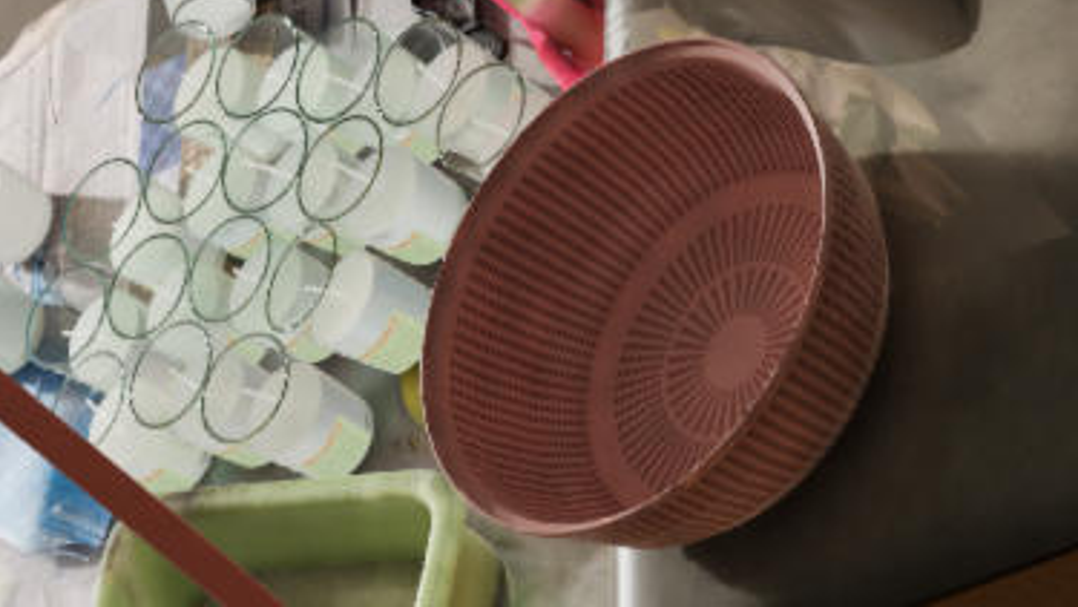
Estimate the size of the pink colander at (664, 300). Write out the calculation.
Physical size ≈ 27.2 cm
Endpoints: (465, 500), (833, 132)
Size in the image = √((833 − 465)² + (500 − 132)²) = 520 px
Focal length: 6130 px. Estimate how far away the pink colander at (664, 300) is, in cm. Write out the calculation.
Distance = focal length × physical size ÷ size in the image = 6130 × 27.2 ÷ 520 = 320.6 cm
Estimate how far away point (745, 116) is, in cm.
316.1
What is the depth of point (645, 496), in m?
3.146
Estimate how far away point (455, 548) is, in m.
3.437
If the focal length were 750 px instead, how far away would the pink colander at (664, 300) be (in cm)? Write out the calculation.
Distance = focal length × physical size ÷ size in the image = 750 × 27.2 ÷ 520 = 39.2 cm
